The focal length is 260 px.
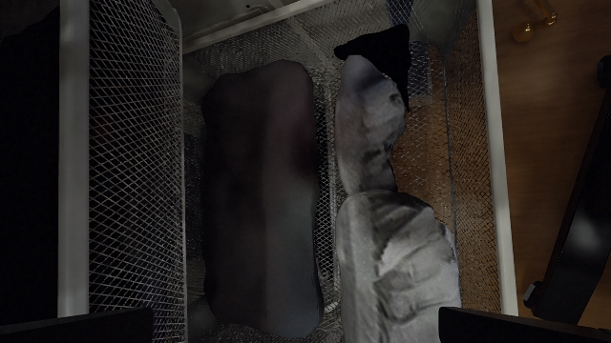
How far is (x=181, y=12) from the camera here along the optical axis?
0.314 meters

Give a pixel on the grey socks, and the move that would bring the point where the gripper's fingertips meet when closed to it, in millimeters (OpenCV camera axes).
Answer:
(357, 116), offset (64, -110, 228)

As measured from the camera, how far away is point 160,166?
201mm

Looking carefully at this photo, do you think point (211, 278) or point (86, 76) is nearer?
point (86, 76)

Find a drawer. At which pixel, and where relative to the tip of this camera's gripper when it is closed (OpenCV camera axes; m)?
(436, 21), offset (0.151, -0.215, 0.214)

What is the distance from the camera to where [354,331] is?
0.290m

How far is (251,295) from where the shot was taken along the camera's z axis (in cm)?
36.9

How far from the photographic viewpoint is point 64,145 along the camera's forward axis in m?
0.128

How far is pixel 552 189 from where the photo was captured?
669mm

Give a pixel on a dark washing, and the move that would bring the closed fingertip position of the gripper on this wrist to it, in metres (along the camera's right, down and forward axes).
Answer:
(273,100), offset (-0.042, -0.145, 0.284)

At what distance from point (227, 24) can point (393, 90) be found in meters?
0.225

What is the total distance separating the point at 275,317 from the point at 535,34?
3.034 feet

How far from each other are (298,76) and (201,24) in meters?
0.140

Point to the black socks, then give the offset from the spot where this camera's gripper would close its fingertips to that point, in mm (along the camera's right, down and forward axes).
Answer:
[390,55], offset (103, -181, 225)

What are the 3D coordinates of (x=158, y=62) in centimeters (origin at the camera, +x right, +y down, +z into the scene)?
(-11.2, -8.3, 19.8)

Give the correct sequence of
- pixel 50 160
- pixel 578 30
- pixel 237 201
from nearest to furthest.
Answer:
pixel 50 160, pixel 237 201, pixel 578 30

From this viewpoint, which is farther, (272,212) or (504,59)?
(504,59)

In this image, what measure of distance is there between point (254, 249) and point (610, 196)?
63.5cm

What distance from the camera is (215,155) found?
40.4cm

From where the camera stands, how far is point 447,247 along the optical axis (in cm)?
25.6

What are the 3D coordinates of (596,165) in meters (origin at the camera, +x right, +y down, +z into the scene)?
(0.595, -0.013, 0.535)
